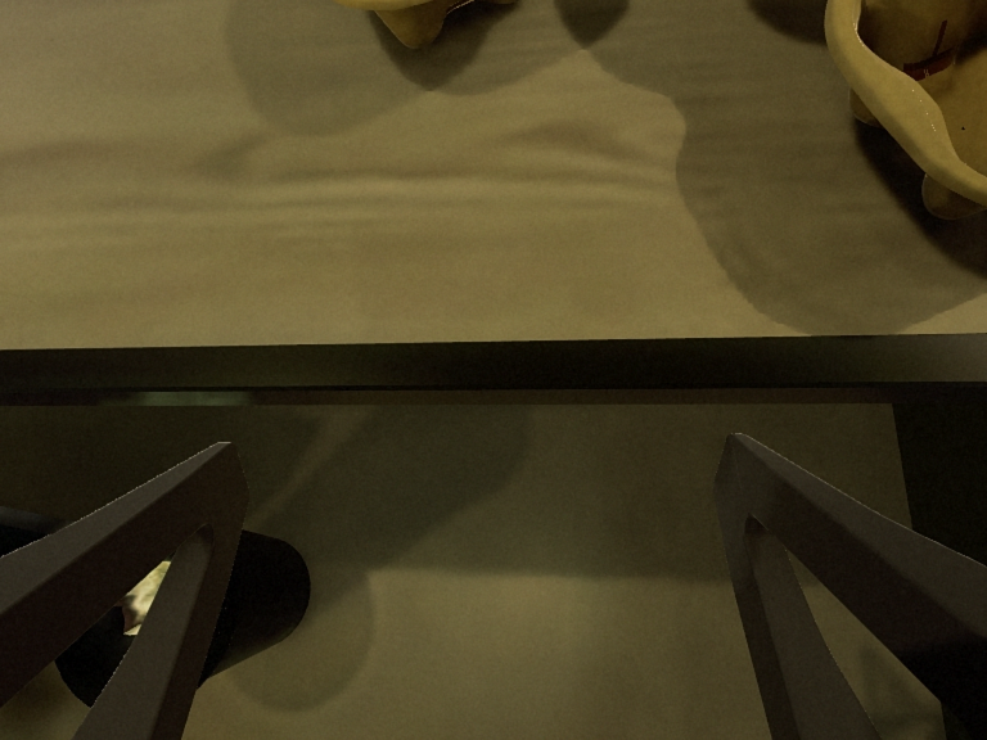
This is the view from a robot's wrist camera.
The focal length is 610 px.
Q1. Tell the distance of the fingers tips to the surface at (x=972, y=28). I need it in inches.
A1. 9.8

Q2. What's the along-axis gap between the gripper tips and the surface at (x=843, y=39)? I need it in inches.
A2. 4.9

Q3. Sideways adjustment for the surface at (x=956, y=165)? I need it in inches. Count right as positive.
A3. 5.1

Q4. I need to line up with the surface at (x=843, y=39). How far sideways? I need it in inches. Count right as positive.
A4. 4.2

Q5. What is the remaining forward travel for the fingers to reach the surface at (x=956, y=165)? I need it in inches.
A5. 3.4

